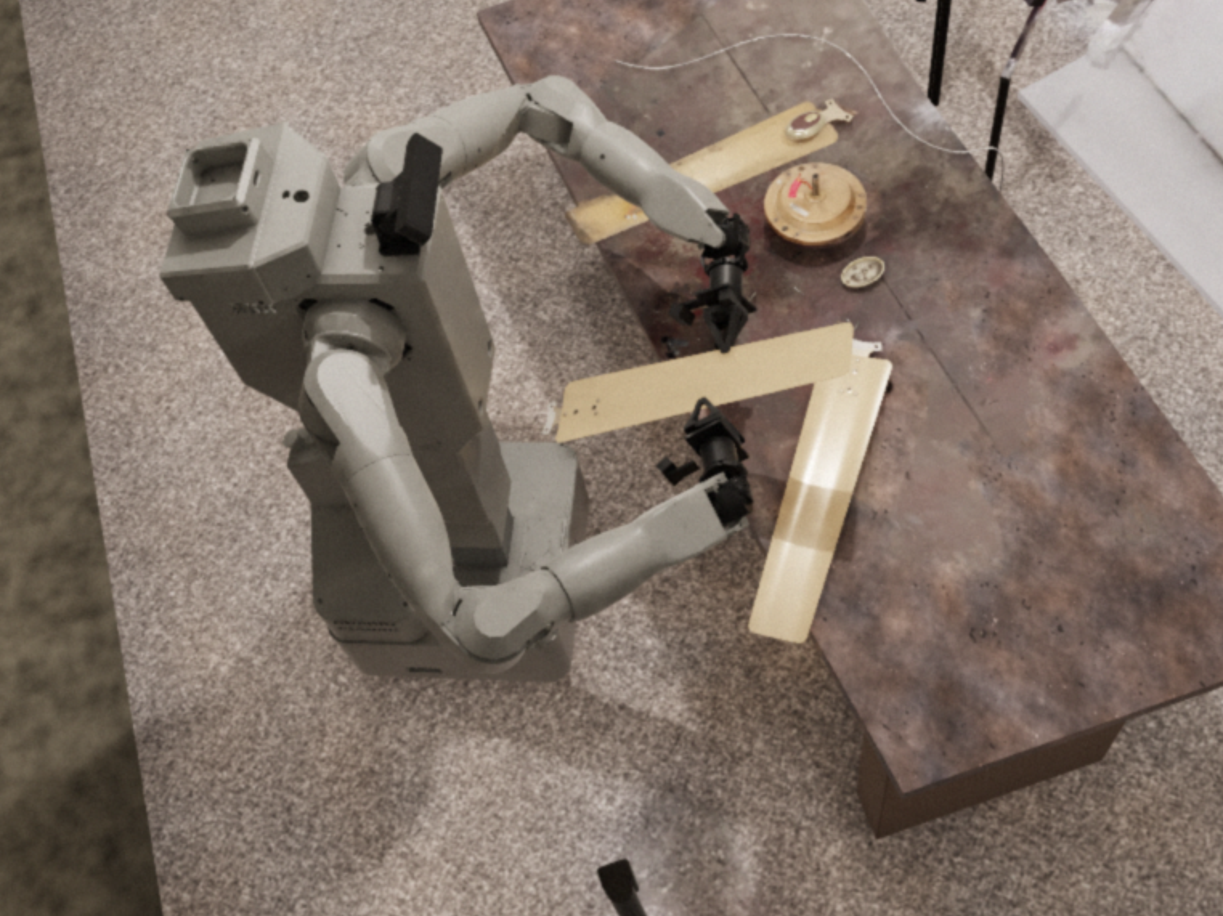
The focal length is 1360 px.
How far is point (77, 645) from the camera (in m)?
3.236
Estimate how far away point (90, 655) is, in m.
3.220
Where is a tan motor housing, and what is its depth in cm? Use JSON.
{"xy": [814, 193], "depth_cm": 259.8}
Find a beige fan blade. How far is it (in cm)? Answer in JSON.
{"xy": [785, 361], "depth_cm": 222.0}
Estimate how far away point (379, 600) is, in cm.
275.6
